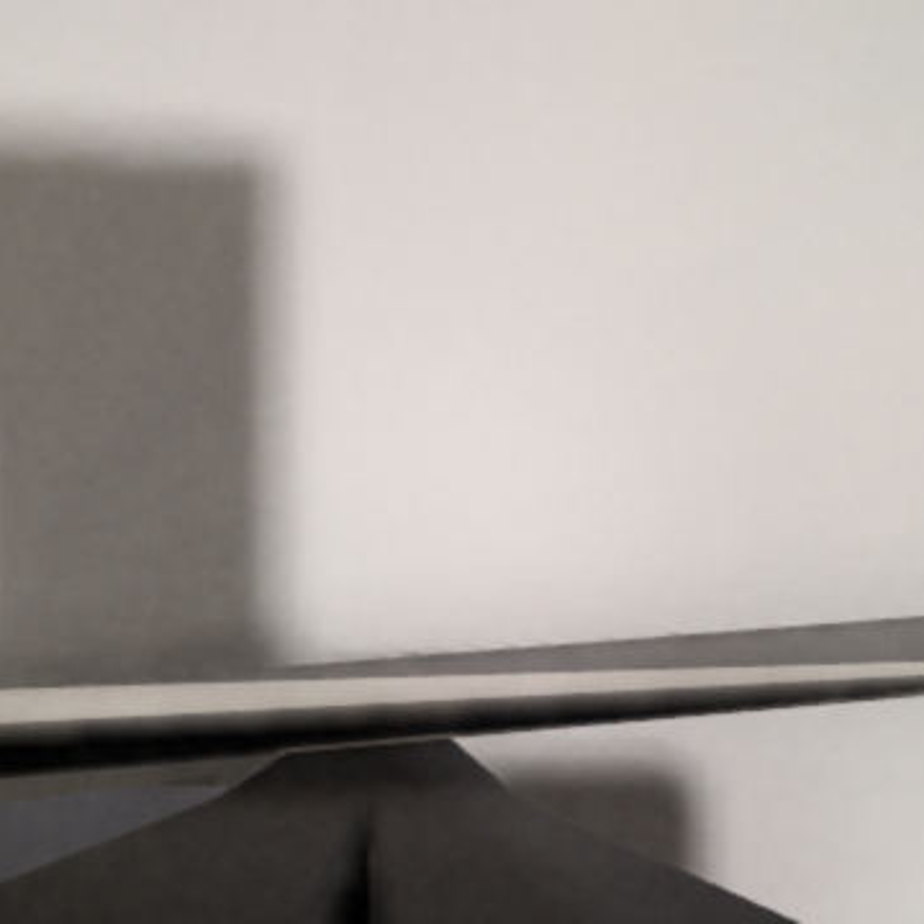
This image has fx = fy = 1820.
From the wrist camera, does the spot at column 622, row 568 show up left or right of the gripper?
Right.
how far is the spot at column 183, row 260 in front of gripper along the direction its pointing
0.049 metres.
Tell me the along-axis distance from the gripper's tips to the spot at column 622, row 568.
0.044 metres.
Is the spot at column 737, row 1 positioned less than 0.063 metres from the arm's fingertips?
No.
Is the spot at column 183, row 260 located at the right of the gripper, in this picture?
No.
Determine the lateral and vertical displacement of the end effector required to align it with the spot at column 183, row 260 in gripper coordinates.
Left: 0.019 metres and up: 0.024 metres.
